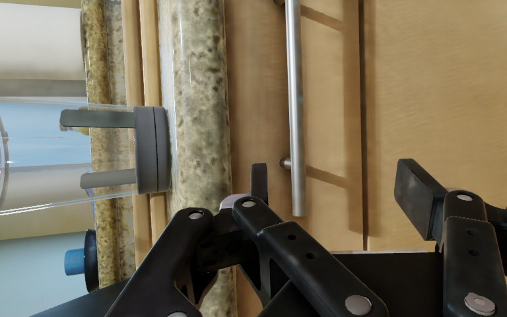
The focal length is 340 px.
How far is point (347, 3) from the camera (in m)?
0.287
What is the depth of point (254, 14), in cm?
26.2
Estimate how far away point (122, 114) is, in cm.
26.5
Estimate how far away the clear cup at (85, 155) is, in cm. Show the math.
Real size ≈ 7.7 cm
Edges: (85, 103), (85, 201)
Size in pixels = 201 − 103 = 98 px
Distance = focal length × real size / size in pixels = 340 × 7.7 / 98 = 26.7 cm
